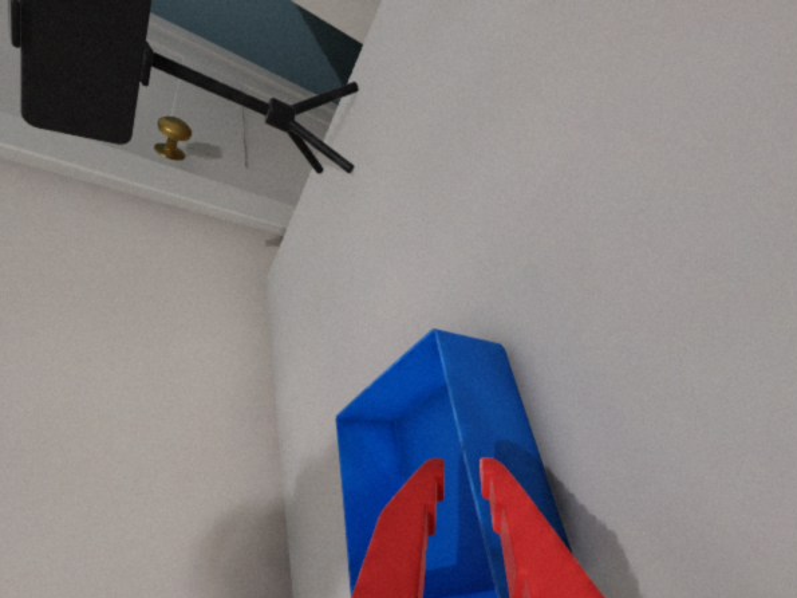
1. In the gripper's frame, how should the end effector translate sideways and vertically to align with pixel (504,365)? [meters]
Right 0.037 m and down 0.015 m.
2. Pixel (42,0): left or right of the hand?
Left.
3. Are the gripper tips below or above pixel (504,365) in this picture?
Below.
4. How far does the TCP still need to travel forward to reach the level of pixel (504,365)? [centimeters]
7.6 cm.
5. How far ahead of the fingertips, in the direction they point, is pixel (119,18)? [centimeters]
28.6 cm.
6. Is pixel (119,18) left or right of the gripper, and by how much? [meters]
Left 0.229 m.
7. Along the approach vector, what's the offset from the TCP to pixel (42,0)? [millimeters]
258 mm.
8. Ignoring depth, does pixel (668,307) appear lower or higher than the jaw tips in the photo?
Higher.
